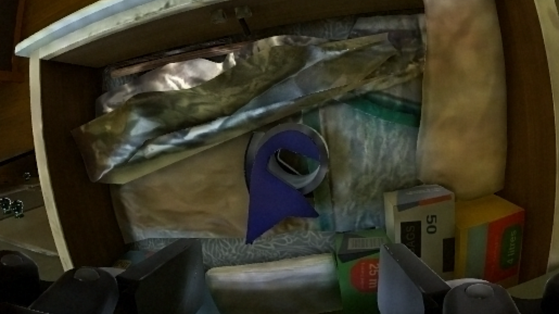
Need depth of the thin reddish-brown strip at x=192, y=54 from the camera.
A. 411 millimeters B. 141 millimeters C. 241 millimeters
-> C.
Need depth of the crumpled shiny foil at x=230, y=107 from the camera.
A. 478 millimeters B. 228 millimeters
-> B.
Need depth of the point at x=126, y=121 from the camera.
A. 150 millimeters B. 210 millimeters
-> B.
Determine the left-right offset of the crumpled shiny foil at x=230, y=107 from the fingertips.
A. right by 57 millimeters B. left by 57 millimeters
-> B.
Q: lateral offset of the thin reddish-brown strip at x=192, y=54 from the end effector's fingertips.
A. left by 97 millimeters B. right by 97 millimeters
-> A.
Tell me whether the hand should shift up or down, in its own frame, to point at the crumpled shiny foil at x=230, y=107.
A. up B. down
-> A.
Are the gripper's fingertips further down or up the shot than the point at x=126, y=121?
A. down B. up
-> A.
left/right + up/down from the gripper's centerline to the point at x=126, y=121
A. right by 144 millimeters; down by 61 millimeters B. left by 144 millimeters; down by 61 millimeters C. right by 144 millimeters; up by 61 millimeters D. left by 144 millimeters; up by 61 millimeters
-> D.
